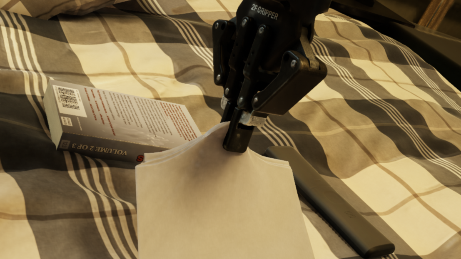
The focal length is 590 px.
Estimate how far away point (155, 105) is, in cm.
69.7
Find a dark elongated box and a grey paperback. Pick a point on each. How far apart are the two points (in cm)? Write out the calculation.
Dark elongated box: pixel (331, 204), depth ≈ 67.1 cm
Grey paperback: pixel (78, 111), depth ≈ 61.4 cm
Difference in the image plane ≈ 29.7 cm
Depth difference = 67.1 - 61.4 = 5.7 cm
Total distance = sqrt(difference in the image plane^2 + depth difference^2) = sqrt(29.7^2 + 5.7^2) = 30.2 cm
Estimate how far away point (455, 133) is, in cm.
107.2
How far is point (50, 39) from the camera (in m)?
0.81
